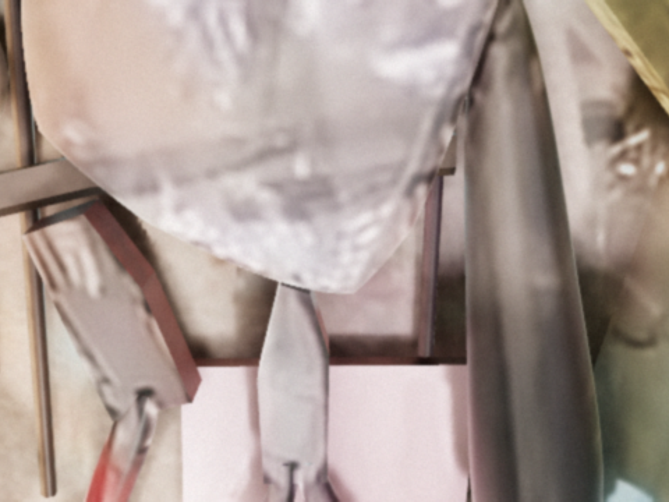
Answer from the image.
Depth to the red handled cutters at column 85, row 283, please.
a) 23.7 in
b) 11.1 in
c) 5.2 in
c) 5.2 in
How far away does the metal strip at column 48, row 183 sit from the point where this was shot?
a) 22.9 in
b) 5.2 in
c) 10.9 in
b) 5.2 in
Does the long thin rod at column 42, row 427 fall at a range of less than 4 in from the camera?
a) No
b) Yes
a) No
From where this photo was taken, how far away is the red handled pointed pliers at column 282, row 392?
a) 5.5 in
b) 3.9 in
a) 5.5 in
